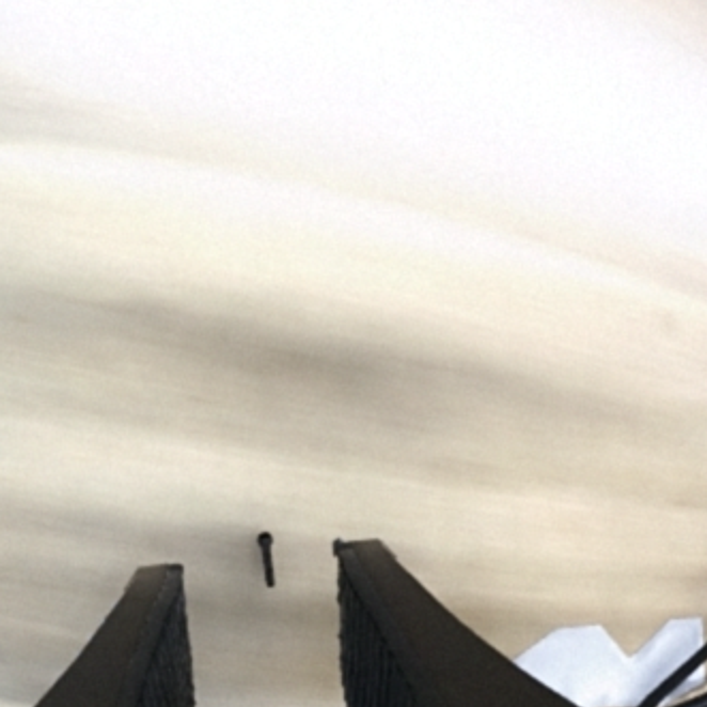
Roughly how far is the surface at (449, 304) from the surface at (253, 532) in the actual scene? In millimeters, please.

Looks like 61 mm.

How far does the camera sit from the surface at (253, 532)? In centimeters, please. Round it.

That's 13 cm.

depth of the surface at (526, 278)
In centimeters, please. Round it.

Approximately 12 cm.

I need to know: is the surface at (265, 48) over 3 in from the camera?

Yes.

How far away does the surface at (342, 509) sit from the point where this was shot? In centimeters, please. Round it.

It's about 13 cm away.

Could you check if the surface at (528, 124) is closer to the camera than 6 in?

Yes.

